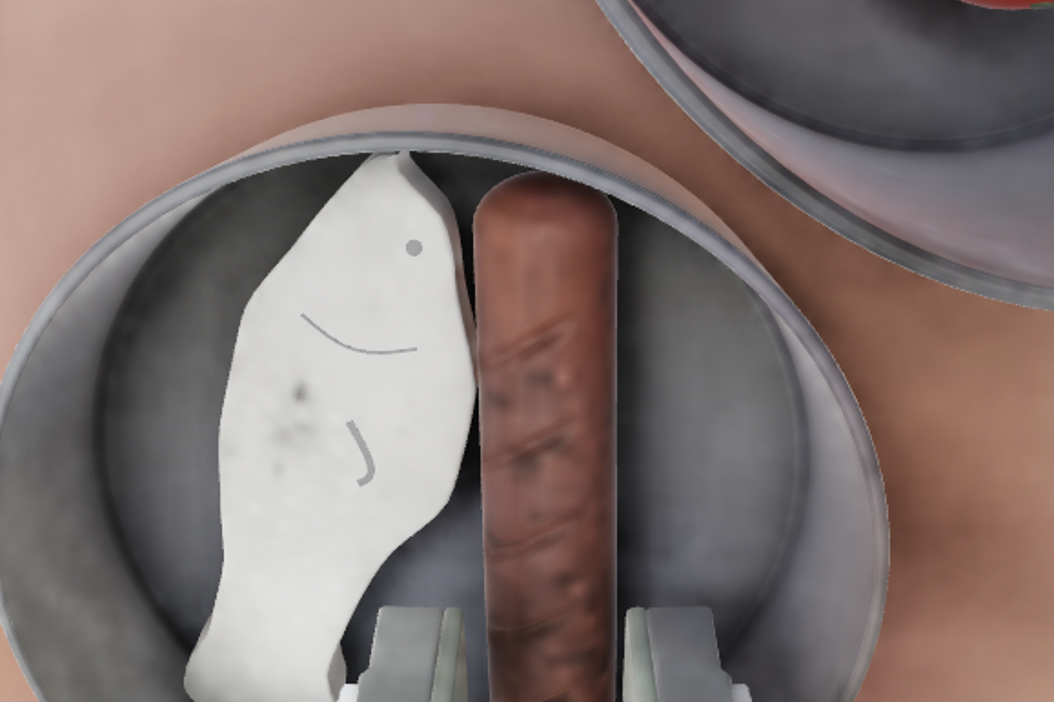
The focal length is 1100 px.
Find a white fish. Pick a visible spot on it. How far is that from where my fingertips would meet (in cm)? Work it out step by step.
Where the fingertips would meet: at (544, 651), depth ≈ 15.4 cm
White fish: at (314, 453), depth ≈ 15.2 cm
Ahead = object depth - fingertip depth = 15.2 - 15.4 = -0.2 cm
Right of the fingertips ≈ -3.3 cm
Down from the fingertips ≈ -2.9 cm
Straight-line distance = sqrt(ahead^2 + right^2 + down^2) = sqrt((-0.2)^2 + (-3.3)^2 + (-2.9)^2) = 4.4 cm
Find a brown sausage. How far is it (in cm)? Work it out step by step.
Location: (567, 448)
Opposite edges: (482, 487), (617, 487)
Size in the image = 617 - 482 = 135 px
True size ≈ 1.9 cm
Distance = focal length * true size / size in the image = 1100 * 1.9 / 135 = 15.5 cm
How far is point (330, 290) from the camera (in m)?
0.145
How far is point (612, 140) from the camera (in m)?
0.158
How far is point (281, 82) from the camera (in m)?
0.156
